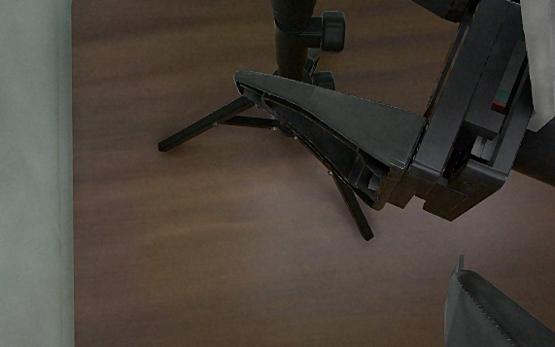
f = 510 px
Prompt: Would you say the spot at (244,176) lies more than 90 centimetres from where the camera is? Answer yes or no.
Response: No

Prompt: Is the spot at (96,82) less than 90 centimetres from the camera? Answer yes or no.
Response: Yes

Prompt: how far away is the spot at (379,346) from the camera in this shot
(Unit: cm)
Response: Around 33.8 centimetres

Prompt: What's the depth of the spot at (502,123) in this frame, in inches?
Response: Around 6.4 inches

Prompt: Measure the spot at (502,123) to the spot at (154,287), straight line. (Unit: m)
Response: Around 0.261 metres

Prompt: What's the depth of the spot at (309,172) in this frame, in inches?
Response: Around 14.5 inches

